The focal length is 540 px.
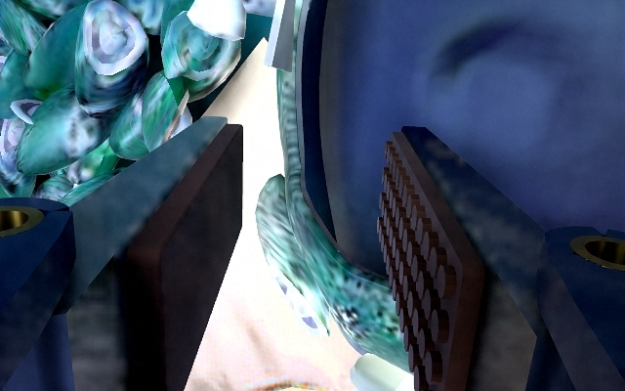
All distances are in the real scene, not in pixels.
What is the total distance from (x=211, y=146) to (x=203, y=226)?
19 mm

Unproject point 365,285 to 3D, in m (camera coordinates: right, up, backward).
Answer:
(0.010, -0.017, -0.099)

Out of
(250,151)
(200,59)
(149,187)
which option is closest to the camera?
(149,187)

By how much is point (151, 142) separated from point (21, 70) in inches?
3.38

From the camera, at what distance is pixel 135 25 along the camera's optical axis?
0.174 metres

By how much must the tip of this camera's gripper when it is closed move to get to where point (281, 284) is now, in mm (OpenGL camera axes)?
(-7, -24, -31)

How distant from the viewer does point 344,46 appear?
121 mm

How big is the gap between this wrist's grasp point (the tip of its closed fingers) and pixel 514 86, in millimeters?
45

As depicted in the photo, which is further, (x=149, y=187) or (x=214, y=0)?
(x=214, y=0)

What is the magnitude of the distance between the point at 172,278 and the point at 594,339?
1.45 inches

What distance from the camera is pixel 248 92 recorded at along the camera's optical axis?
17.1 centimetres

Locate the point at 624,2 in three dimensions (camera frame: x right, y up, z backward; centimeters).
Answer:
(5.2, 3.2, -9.0)

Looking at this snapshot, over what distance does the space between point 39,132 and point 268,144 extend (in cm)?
7.9

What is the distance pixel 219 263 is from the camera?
79 millimetres

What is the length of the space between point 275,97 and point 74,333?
134 millimetres

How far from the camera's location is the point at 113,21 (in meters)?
0.174

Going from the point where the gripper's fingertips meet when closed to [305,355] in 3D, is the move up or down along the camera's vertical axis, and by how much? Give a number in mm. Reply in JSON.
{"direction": "down", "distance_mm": 60}

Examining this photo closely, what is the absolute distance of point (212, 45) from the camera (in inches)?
5.87

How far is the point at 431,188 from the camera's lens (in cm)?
6.8

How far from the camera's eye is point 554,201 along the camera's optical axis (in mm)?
108

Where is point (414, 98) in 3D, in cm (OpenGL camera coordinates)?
(2.2, 2.1, -11.6)

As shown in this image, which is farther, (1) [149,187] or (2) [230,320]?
(2) [230,320]

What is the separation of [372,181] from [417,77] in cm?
2.7

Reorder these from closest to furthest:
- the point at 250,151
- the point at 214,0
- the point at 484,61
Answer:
the point at 214,0 < the point at 484,61 < the point at 250,151

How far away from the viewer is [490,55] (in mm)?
107

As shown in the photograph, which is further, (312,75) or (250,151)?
(250,151)

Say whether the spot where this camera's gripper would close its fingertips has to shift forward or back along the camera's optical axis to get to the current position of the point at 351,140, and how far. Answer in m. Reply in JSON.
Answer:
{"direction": "forward", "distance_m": 0.029}
